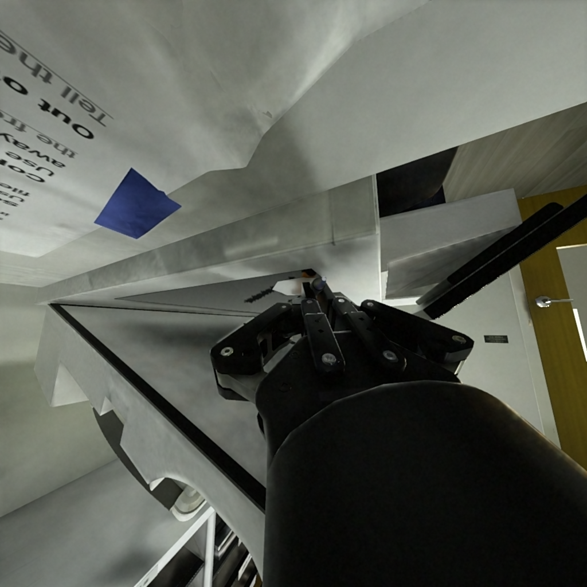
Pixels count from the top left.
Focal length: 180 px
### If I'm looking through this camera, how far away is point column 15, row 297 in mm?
351

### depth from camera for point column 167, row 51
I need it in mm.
39

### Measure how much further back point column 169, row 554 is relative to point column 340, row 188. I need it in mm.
169

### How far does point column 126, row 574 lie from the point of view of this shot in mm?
245

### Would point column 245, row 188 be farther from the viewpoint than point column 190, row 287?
Nope.

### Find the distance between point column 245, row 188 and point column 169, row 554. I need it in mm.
500

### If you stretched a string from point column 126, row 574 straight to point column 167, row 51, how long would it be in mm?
513

